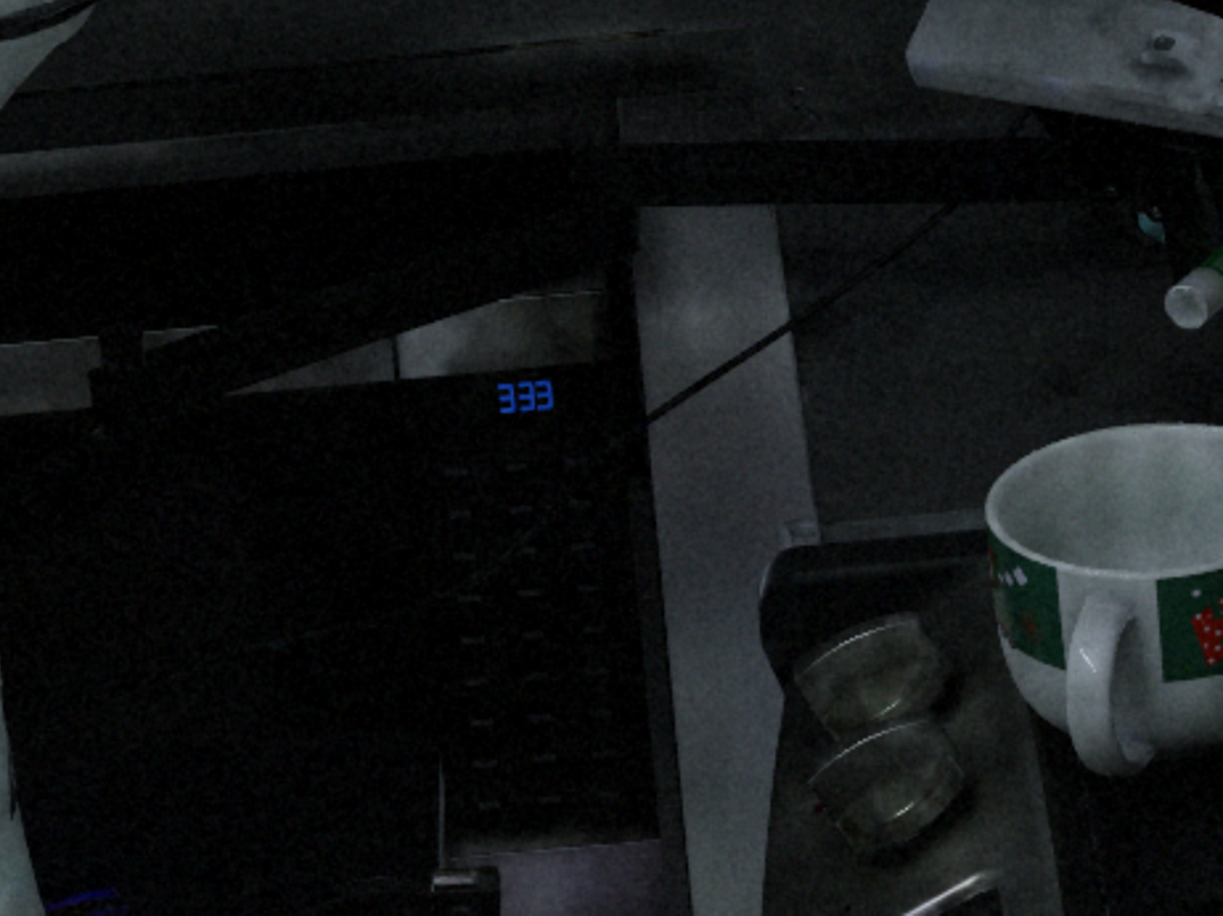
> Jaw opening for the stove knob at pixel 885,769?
0.05 m.
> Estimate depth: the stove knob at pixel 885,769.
3.48 m.
